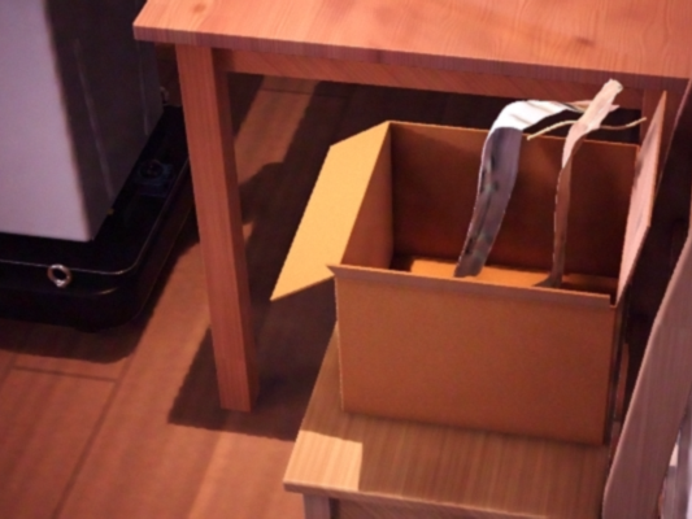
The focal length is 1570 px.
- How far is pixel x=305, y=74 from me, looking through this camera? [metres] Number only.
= 2.12
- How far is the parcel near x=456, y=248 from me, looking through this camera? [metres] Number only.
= 2.12
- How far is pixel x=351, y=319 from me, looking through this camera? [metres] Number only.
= 1.82
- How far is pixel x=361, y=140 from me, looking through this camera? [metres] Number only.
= 2.01
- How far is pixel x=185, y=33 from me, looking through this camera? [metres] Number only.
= 2.05
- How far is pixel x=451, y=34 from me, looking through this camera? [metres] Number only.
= 2.01
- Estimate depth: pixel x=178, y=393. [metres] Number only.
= 2.59
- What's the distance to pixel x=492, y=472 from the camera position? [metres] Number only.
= 1.84
